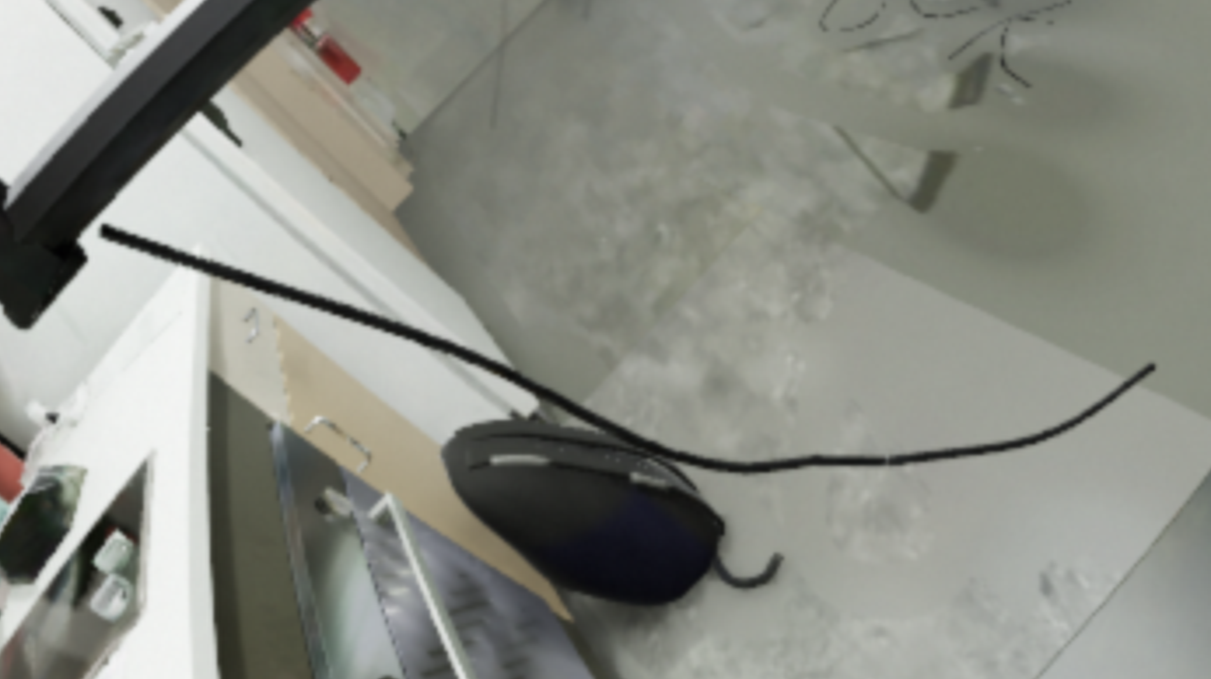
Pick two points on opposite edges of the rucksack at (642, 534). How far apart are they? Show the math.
Physical span ≈ 54.4 cm
Opposite edges: (441, 449), (760, 584)
Span in pixels = √((760 - 441)² + (584 - 449)²) = 346 px
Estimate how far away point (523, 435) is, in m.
1.48
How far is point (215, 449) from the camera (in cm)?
94.0
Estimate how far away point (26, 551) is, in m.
0.93
